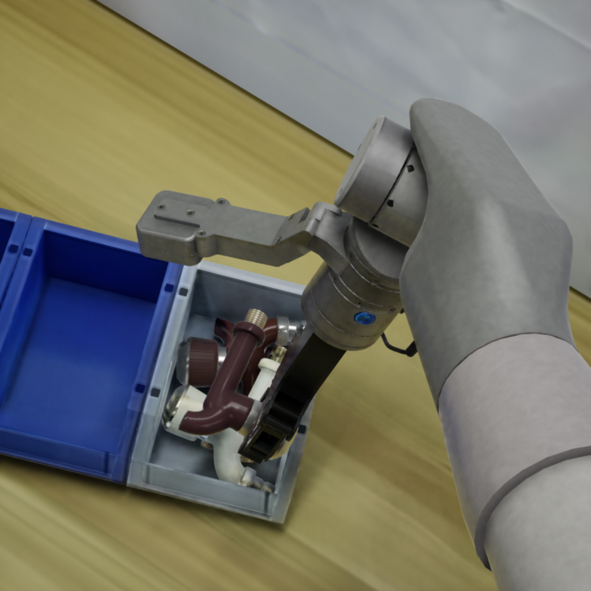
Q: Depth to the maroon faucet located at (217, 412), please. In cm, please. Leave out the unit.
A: 94.9
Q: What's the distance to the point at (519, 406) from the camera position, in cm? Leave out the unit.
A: 57.9
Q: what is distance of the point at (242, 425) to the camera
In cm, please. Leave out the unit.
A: 95.5
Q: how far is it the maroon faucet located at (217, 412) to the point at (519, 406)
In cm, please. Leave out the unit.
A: 40.1
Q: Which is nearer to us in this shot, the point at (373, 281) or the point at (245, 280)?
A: point at (373, 281)
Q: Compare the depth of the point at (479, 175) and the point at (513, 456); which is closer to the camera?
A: point at (513, 456)
